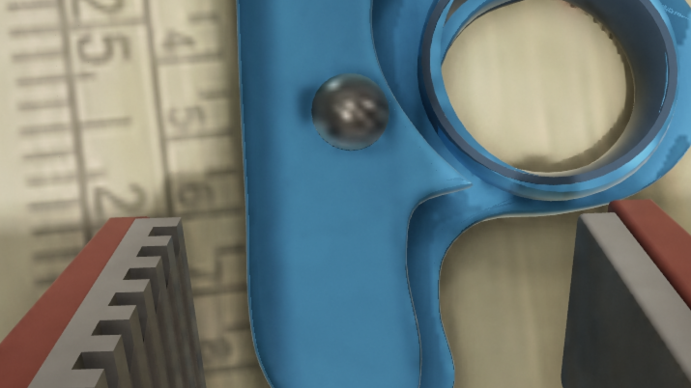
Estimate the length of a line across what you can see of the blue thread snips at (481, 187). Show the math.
True span ≈ 5.0 cm
Endpoints: (244, 194), (654, 183)
Apparent span = sqrt((654 - 244)^2 + (194 - 183)^2) = 410 px
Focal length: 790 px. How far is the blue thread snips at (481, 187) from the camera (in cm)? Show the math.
Distance = focal length * true span / apparent span = 790 * 5.0 / 410 = 9.6 cm
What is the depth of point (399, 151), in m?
0.089
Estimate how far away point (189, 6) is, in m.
0.100
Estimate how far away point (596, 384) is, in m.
0.065
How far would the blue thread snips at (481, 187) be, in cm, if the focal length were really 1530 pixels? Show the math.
Distance = focal length * true span / apparent span = 1530 * 5.0 / 410 = 18.7 cm
